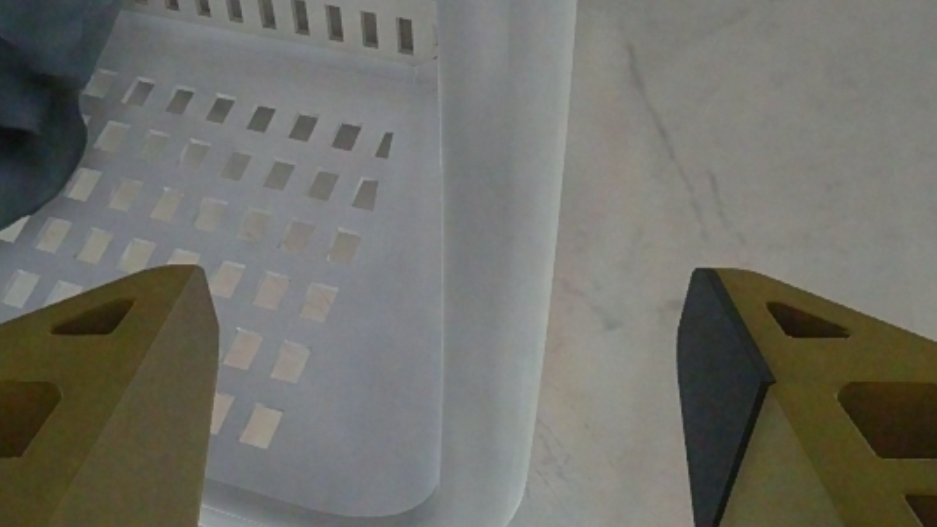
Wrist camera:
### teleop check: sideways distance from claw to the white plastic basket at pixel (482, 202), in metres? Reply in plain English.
Close to 0.004 m right.

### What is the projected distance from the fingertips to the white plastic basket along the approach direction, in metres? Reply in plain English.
0.015 m.

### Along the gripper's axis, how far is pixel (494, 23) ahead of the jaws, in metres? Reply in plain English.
Pixel (494, 23): 0.015 m.

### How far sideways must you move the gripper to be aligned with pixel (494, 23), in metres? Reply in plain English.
0.005 m right or so.

